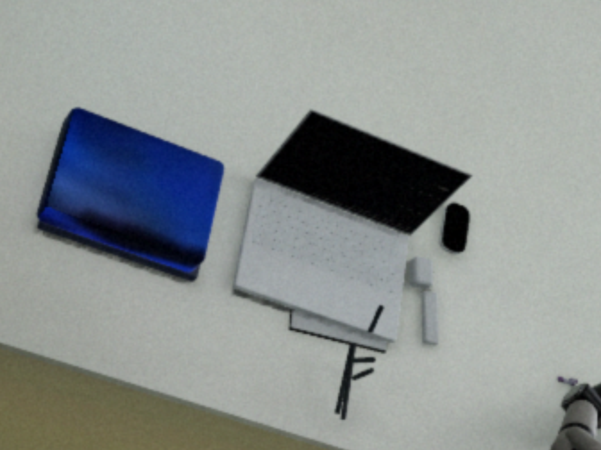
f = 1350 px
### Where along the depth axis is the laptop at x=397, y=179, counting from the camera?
About 2.35m

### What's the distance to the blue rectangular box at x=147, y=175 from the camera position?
About 2.20m

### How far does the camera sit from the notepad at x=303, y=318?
About 2.33m

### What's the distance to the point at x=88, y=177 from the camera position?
About 2.16m

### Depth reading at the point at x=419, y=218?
About 2.44m

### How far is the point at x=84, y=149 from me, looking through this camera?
About 2.17m

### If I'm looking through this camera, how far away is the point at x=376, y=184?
About 2.37m

